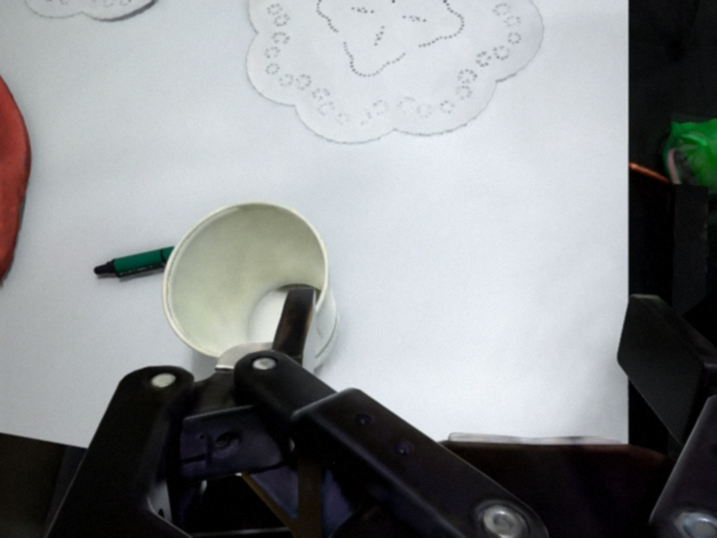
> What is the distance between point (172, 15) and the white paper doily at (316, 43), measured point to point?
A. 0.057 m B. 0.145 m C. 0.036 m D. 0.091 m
B
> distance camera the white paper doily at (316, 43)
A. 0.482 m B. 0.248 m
A
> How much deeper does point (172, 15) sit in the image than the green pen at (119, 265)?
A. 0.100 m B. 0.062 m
A
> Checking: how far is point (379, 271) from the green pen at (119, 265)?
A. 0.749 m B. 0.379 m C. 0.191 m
C
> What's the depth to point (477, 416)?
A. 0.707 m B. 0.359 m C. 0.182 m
B
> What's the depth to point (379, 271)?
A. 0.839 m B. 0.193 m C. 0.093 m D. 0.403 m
D
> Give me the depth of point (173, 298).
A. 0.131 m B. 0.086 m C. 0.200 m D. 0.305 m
D
